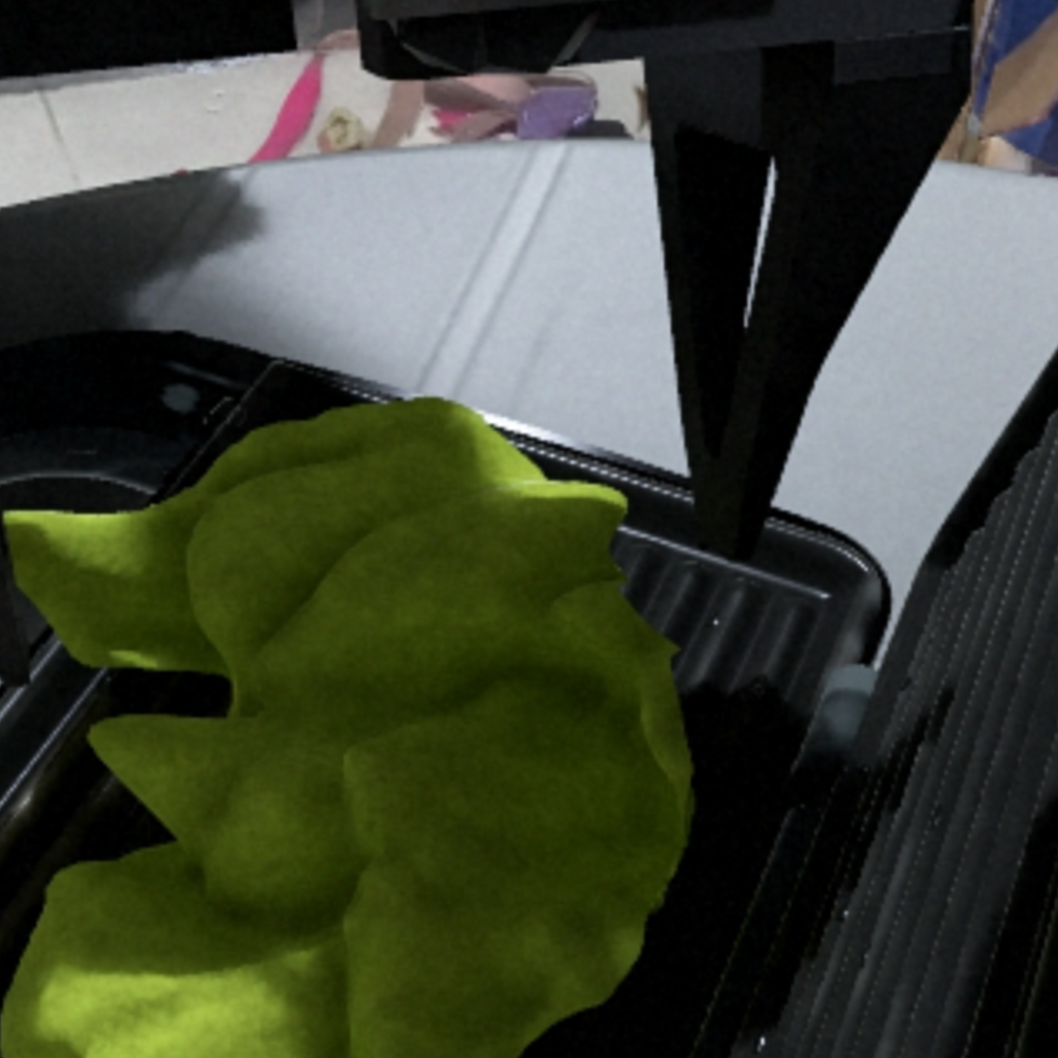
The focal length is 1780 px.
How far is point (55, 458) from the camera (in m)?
0.354
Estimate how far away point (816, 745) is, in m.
0.304
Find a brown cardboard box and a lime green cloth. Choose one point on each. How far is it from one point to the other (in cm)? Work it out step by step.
Brown cardboard box: pixel (1026, 75), depth: about 155.2 cm
Lime green cloth: pixel (288, 972), depth: about 24.1 cm
Offset in the image plane: about 70.6 cm
Depth offset = 155.2 - 24.1 = 131.1 cm
Straight-line distance = sqrt(offset in the image plane^2 + depth offset^2) = sqrt(70.6^2 + 131.1^2) = 148.9 cm
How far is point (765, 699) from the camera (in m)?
0.321
